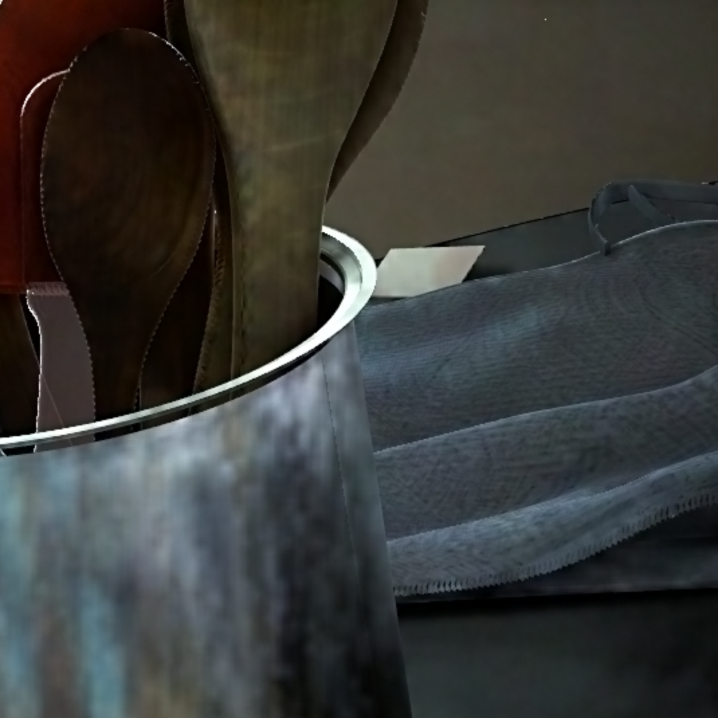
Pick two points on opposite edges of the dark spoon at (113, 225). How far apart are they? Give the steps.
Physical span ≈ 3.8 cm
Opposite edges: (43, 225), (203, 225)
Span in pixels = 203 - 43 = 160 px
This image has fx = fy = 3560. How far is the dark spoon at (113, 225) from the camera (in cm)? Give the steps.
Depth = focal length * physical span / span in pixels = 3560 * 3.8 / 160 = 84.5 cm
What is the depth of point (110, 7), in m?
0.84
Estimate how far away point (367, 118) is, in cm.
81.7
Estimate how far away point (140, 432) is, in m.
0.73
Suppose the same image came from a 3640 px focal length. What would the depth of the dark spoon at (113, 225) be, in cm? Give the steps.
Depth = focal length * physical span / span in pixels = 3640 * 3.8 / 160 = 86.5 cm
